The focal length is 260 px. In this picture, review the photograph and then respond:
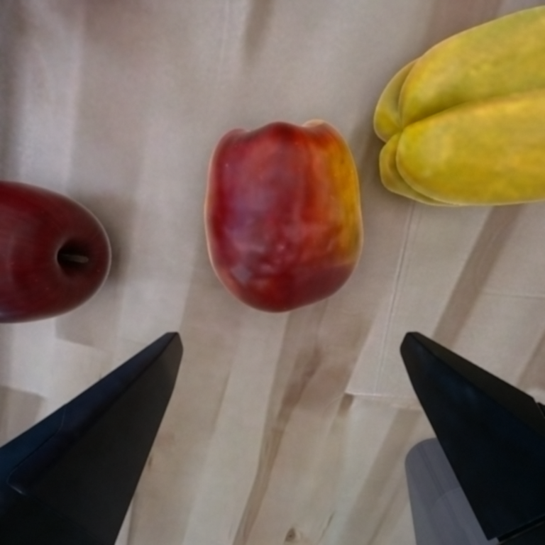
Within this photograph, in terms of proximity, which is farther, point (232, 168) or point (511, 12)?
point (511, 12)

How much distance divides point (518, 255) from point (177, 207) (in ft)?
0.742

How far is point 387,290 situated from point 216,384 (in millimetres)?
144

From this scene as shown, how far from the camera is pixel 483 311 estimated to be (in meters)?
0.181

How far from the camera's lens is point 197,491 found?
0.222 metres

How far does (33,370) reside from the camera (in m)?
0.197

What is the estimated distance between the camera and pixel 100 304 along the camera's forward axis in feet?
0.602

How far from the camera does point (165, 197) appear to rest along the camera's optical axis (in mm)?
166

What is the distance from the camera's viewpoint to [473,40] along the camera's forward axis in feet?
0.303

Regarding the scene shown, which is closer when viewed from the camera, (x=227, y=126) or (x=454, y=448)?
(x=454, y=448)

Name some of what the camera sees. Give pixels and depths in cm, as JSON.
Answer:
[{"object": "red yellow fruit", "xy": [264, 235], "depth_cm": 9.8}]

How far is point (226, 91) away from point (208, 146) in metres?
0.032

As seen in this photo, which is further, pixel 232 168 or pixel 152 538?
pixel 152 538

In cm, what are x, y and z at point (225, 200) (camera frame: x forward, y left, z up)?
(10.1, 1.8, 2.8)

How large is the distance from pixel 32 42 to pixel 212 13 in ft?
0.342

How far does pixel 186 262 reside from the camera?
17.5cm

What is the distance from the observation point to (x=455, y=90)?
97mm

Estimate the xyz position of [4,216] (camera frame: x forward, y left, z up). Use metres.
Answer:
(0.108, 0.112, 0.024)
